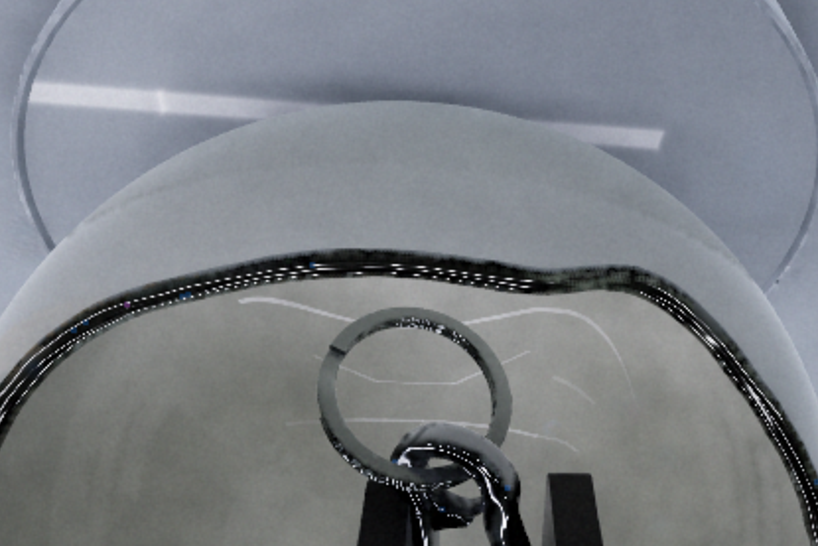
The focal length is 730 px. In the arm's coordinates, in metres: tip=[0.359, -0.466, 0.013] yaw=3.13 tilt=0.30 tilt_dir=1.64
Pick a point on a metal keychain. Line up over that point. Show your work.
Metal keychain: at (438, 320)
Going straight down, the gripper lands at: (469, 230)
Gap right in the image ≈ -0.005 m
Gap up in the image ≈ 0.020 m, after correcting for the viewing angle (in raw pixels, the point is below the landing spot)
Image right, in the arm's axes = (cos(yaw), sin(yaw)) = (cos(3.13), sin(3.13)) = (-1.000, 0.012)
Image up, in the arm's axes = (-sin(yaw), cos(yaw)) = (-0.012, -1.000)
Move = gap right * image right + gap up * image up = -0.005 * (-1.000, 0.012) + 0.020 * (-0.012, -1.000) = (0.005, -0.020) m
Target = tip + move = (0.359, -0.466) + (0.005, -0.020) = (0.364, -0.486) m
Length of the move = sqrt(0.005^2 + (-0.020)^2) = 0.021 m
Lined up already (within 0.02 m)? 0.021 >= 0.02, so no
